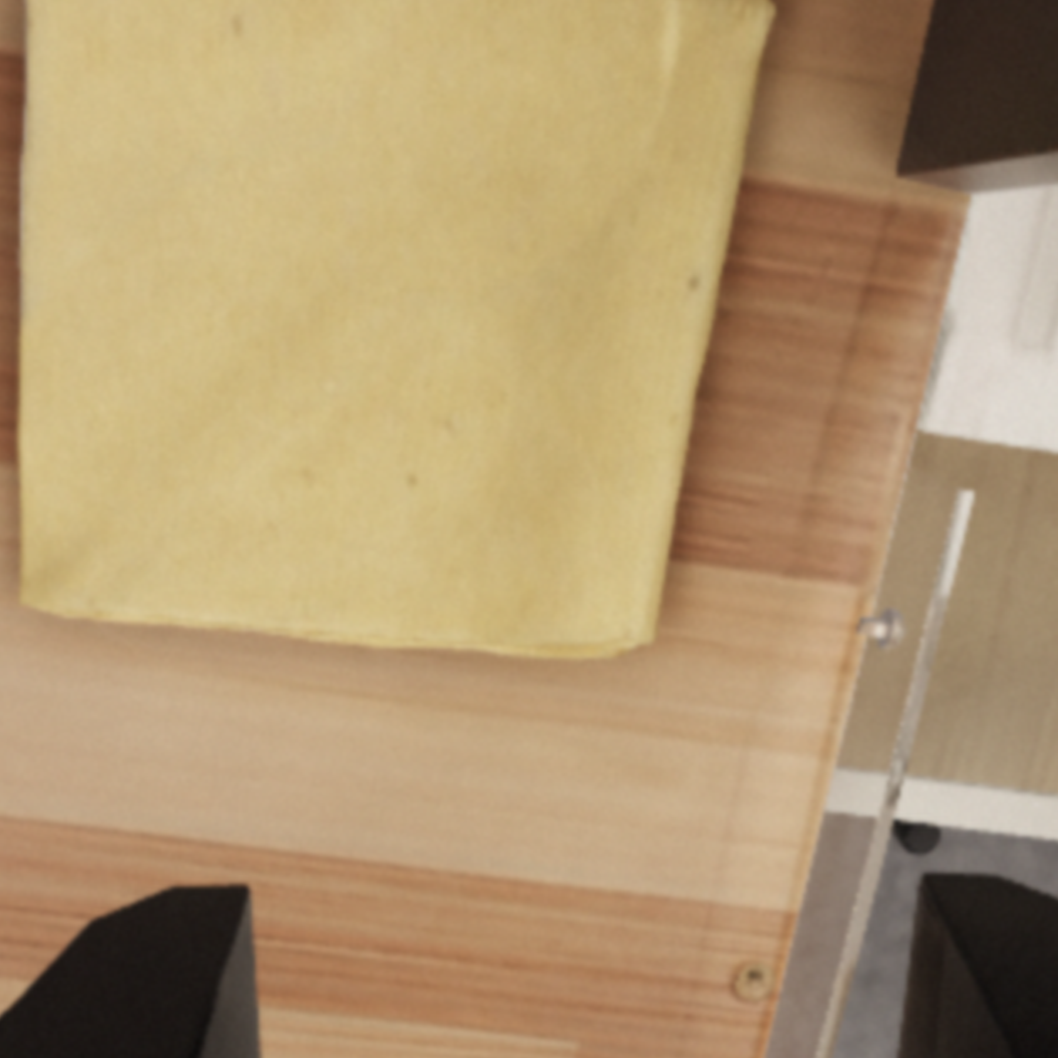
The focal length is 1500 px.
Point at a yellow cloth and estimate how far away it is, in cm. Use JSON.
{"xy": [283, 243], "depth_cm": 22.2}
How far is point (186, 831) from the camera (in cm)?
25.9
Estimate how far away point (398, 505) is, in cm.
23.5
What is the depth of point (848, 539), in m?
0.25
